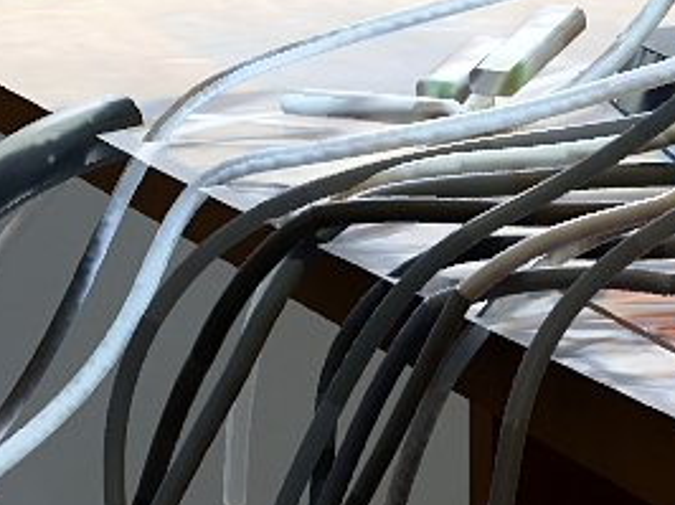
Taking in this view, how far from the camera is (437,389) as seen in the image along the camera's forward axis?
2.435 feet

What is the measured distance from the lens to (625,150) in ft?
2.548

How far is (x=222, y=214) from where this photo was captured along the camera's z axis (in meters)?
0.870

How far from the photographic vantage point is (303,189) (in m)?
0.826

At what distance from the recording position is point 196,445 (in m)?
0.803

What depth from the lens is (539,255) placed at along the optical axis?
2.410ft

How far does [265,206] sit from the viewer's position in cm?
82.4

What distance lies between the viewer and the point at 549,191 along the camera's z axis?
2.537 ft
